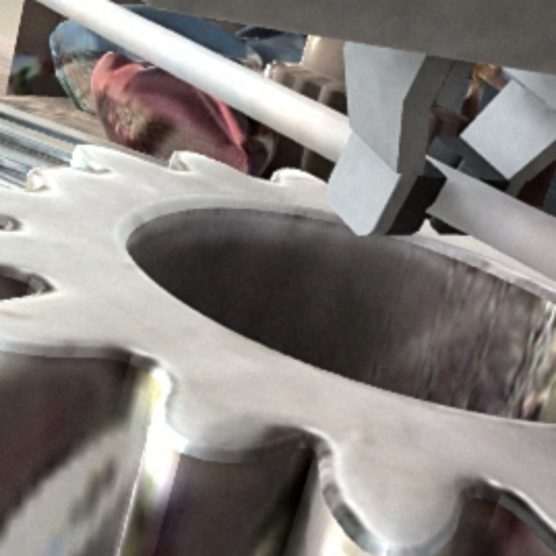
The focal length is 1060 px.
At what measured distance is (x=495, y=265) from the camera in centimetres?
32.8

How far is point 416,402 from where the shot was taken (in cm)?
20.5

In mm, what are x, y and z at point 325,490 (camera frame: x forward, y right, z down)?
(165, 7, 33)

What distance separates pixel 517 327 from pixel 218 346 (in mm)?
144

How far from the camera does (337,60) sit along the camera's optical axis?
93.0cm

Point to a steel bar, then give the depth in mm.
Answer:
(54, 145), 753 mm

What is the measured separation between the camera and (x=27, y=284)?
0.22m

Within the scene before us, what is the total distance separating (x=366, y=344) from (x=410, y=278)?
2.7cm

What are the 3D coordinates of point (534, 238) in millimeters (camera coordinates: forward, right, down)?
(205, 50, -8)

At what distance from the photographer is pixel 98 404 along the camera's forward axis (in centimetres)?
19.4

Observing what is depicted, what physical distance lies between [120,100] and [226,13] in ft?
2.54

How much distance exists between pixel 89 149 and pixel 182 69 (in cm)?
4.6

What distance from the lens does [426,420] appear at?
0.20 m

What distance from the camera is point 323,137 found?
25.3 cm

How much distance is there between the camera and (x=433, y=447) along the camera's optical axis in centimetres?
18.7

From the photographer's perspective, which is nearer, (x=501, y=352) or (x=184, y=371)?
(x=184, y=371)
